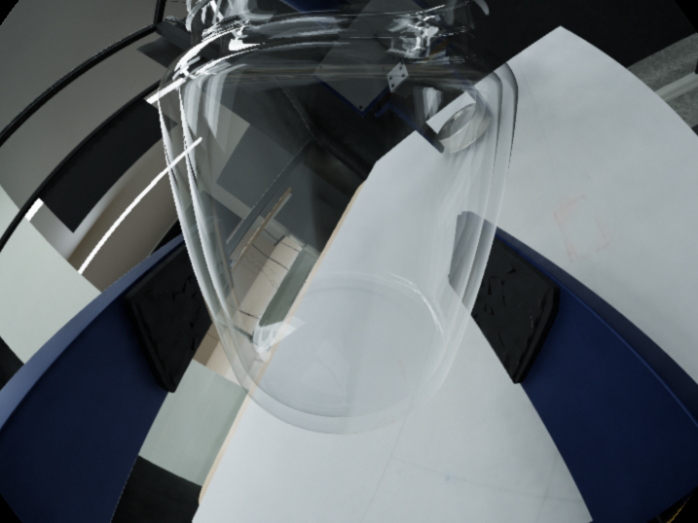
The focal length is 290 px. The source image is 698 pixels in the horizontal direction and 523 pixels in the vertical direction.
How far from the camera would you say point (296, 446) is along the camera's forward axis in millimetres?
214

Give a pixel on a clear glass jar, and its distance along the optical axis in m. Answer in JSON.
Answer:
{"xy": [360, 139], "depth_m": 0.028}

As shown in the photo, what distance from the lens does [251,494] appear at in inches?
8.26

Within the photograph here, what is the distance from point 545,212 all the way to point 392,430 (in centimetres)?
16.4

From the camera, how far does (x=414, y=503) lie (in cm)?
10.4

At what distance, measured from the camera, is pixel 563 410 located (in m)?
0.038

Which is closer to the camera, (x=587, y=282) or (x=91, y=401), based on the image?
(x=91, y=401)

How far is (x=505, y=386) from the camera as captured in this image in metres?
0.113

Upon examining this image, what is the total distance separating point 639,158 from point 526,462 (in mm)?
170

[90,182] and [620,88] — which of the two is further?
[90,182]

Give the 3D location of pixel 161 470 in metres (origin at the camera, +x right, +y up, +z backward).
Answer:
(-0.713, -0.798, -0.727)

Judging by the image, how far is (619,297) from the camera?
85 mm

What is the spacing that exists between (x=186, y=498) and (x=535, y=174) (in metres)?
1.386

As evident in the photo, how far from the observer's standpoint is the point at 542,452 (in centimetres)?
7.8

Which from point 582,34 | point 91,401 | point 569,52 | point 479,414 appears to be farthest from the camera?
point 582,34

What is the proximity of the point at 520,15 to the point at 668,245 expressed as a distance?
127.1 cm

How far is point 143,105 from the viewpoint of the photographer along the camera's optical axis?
0.934m

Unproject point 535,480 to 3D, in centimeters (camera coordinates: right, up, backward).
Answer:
(7.2, -8.5, -7.1)
